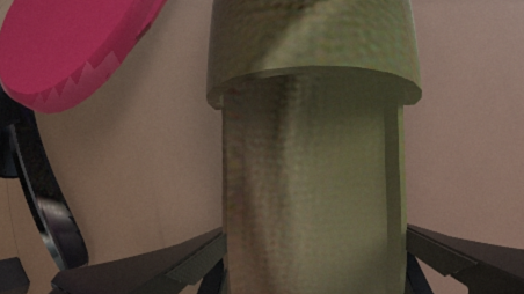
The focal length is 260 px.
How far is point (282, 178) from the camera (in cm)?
10.2
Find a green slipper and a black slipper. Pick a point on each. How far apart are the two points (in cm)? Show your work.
Green slipper: pixel (325, 162), depth ≈ 10.2 cm
Black slipper: pixel (9, 130), depth ≈ 15.8 cm
Offset across the image ≈ 33.8 cm
Depth offset = 15.8 - 10.2 = 5.6 cm
Distance = sqrt(offset across the image^2 + depth offset^2) = sqrt(33.8^2 + 5.6^2) = 34.3 cm
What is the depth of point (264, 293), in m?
0.092
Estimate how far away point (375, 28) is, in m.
0.071
